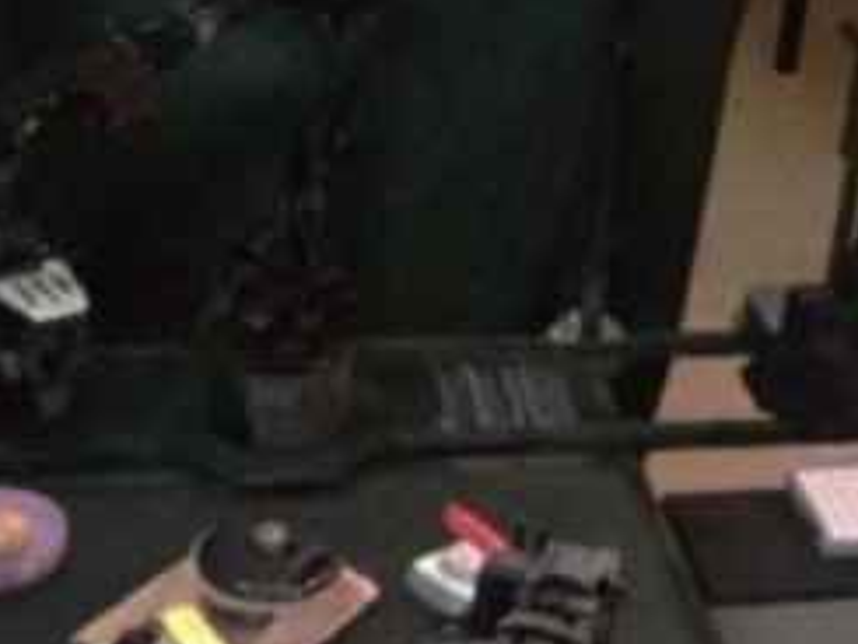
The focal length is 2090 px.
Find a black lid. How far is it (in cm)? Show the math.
Pixel: (264, 547)
Edges: (193, 558), (342, 558)
Span in the image = 342 - 193 = 149 px
Actual span ≈ 11.3 cm
Depth = focal length · actual span / span in the image = 2090 · 11.3 / 149 = 158.5 cm
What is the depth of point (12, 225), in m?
1.528
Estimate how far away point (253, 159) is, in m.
1.945
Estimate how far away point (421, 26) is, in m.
1.871
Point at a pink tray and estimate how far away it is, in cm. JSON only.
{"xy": [351, 593], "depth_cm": 168.1}
